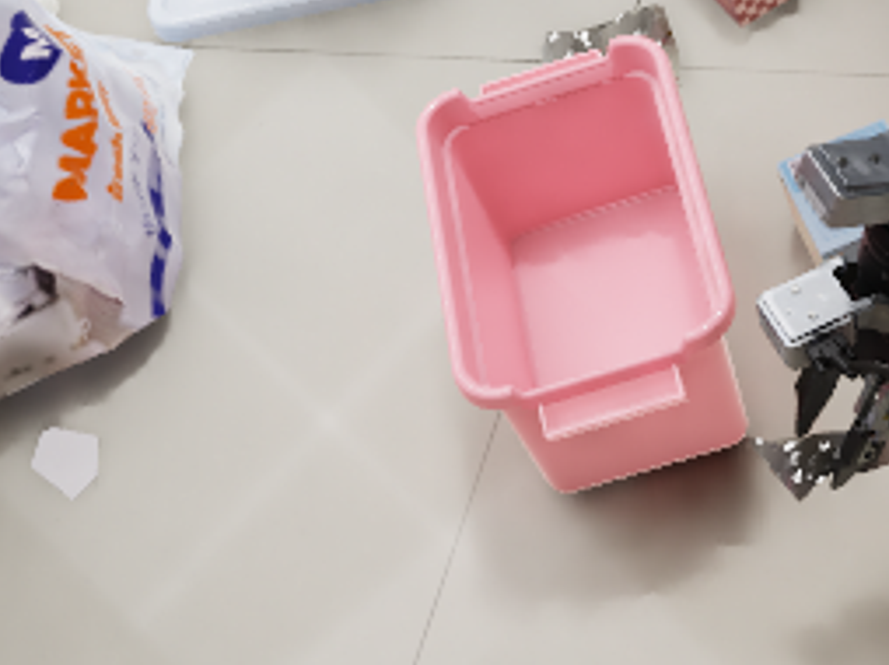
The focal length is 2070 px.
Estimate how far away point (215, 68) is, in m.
1.821
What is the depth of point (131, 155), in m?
1.672
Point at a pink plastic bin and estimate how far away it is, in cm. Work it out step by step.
Position in the image: (589, 271)
Edges: (522, 74), (633, 473)
Size in the image = sqrt((633 - 522)^2 + (473 - 74)^2) = 414 px
True size ≈ 29.5 cm
Distance = focal length * true size / size in the image = 2070 * 29.5 / 414 = 147.5 cm
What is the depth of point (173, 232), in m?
1.684
